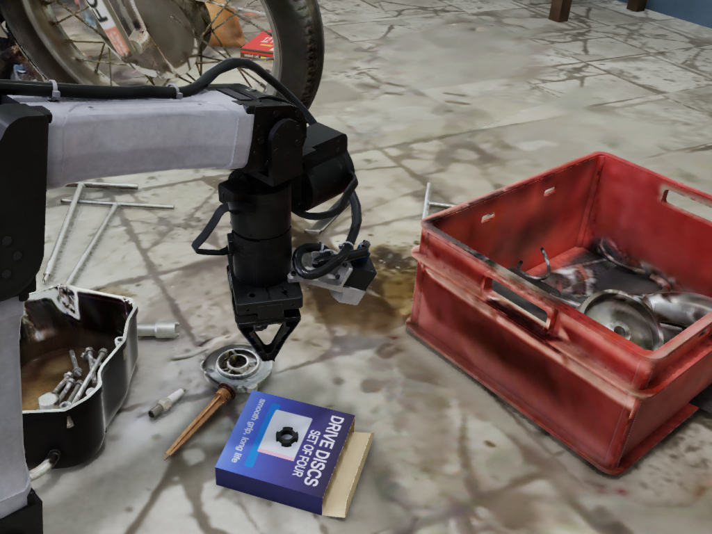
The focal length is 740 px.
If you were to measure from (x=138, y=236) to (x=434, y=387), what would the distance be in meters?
0.58

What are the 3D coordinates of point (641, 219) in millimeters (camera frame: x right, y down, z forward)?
(454, -76, 1169)

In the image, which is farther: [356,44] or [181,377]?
[356,44]

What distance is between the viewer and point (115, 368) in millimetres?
841

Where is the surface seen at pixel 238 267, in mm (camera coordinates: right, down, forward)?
(-113, 0, 705)

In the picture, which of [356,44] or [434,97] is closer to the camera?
[434,97]

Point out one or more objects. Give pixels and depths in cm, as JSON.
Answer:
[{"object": "copper-brown tapered rod", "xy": [224, 386], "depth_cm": 90.2}]

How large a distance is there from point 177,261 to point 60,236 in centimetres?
19.9

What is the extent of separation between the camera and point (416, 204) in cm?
138.0

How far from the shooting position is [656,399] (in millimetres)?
842

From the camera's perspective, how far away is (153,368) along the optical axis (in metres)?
0.96

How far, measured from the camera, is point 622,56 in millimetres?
2279

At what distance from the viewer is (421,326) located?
103.8cm

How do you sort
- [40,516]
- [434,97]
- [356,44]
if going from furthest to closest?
[356,44], [434,97], [40,516]

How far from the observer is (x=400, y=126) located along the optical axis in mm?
1696

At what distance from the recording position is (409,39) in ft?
7.53

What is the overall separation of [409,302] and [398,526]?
40.6 cm

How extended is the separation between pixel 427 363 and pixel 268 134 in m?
0.49
